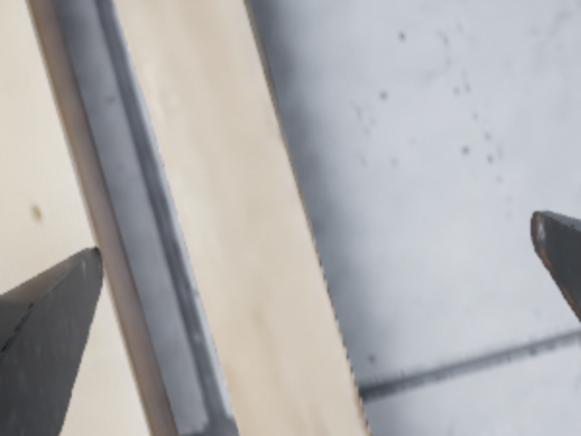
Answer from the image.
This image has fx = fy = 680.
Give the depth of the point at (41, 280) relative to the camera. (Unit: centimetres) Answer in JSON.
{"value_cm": 10.6}
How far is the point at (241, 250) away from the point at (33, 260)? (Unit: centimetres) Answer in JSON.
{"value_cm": 5.3}
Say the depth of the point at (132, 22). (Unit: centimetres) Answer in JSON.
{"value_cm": 16.4}
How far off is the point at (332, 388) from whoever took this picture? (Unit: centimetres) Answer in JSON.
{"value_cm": 17.6}
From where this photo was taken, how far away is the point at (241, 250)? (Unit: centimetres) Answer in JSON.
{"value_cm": 17.2}
